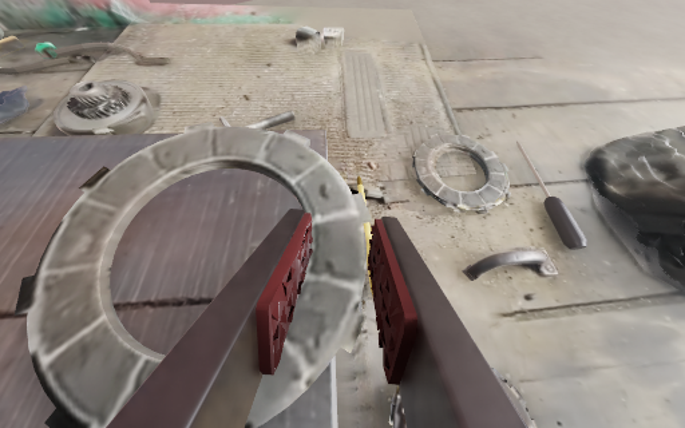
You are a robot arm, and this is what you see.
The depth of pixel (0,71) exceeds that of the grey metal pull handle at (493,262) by 13.4 cm.
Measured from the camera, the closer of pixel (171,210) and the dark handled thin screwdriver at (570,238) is pixel (171,210).
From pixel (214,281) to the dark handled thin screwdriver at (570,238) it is 30.5 cm.
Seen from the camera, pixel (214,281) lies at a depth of 10.3 cm.
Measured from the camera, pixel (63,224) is 7.5 cm away.
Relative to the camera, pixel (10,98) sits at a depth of 28.1 cm.
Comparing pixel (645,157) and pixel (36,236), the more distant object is pixel (645,157).
